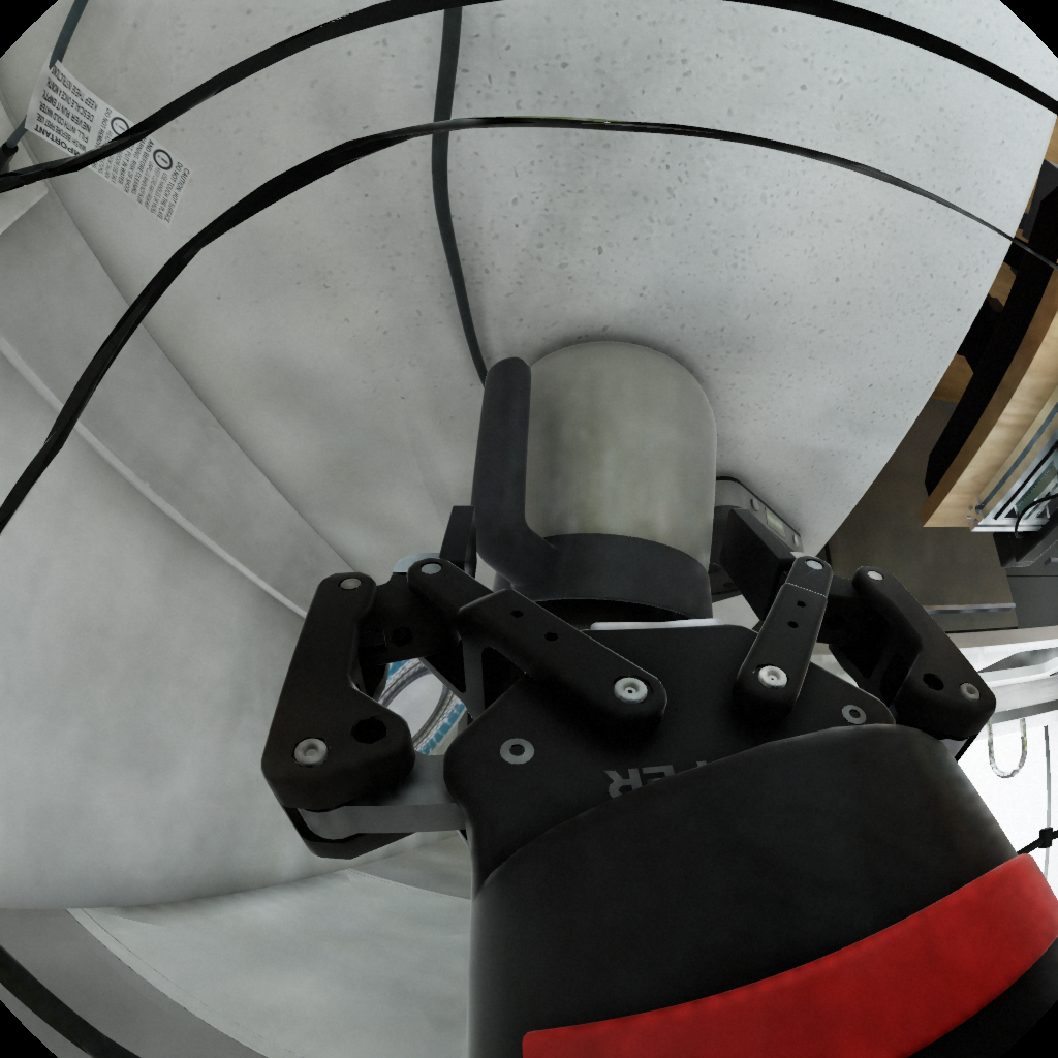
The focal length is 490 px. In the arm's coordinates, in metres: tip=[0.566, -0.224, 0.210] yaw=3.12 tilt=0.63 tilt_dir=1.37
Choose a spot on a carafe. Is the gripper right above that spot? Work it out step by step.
Carafe: pixel (590, 514)
Going straight down, the gripper lands at: (605, 268)
Offset right in the image ≈ 0.004 m
Offset up in the image ≈ -0.062 m
Image right, in the arm's axes = (cos(yaw), sin(yaw)) = (cos(3.12), sin(3.12)) = (-1.000, 0.022)
Image up, in the arm's axes = (-sin(yaw), cos(yaw)) = (-0.022, -1.000)
Move = offset right × image right + offset up × image up = 0.004 × (-1.000, 0.022) + (-0.062) × (-0.022, -1.000) = (-0.003, 0.062) m
Goal = tip + move = (0.566, -0.224) + (-0.003, 0.062) = (0.563, -0.162) m
Length of the move = √((-0.003)² + 0.062²) = 0.062 m
Lined up (within 0.02 m)? 0.062 ≥ 0.02, so no
